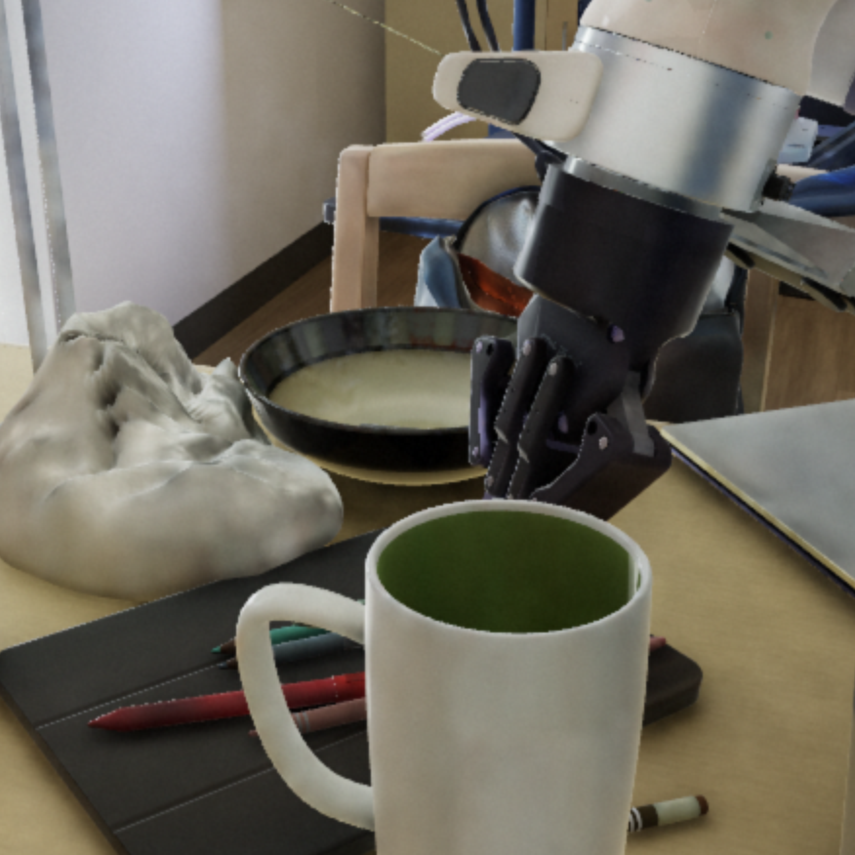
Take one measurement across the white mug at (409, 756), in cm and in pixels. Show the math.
True size ≈ 11.8 cm
Edge pixels: (263, 746), (634, 773)
Size in the image = √((634 − 263)² + (773 − 746)²) = 372 px
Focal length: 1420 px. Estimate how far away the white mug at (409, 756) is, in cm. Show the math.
Distance = focal length × true size / size in the image = 1420 × 11.8 / 372 = 45.0 cm
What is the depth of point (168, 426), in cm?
73.6
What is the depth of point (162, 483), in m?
0.692
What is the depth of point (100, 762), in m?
0.551
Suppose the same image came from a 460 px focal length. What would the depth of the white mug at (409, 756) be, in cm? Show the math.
Distance = focal length × true size / size in the image = 460 × 11.8 / 372 = 14.6 cm
